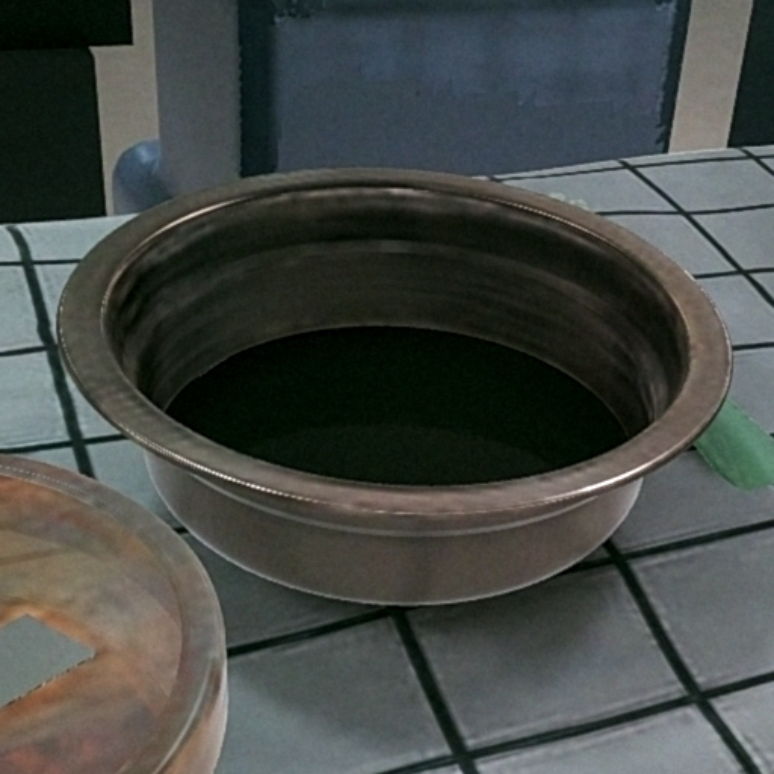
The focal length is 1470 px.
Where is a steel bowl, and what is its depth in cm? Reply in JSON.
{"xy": [318, 378], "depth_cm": 33.5}
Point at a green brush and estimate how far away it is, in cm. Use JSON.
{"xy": [759, 457], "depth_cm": 34.2}
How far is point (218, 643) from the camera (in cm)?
17.8
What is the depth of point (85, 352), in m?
0.271
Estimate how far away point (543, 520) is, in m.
0.274
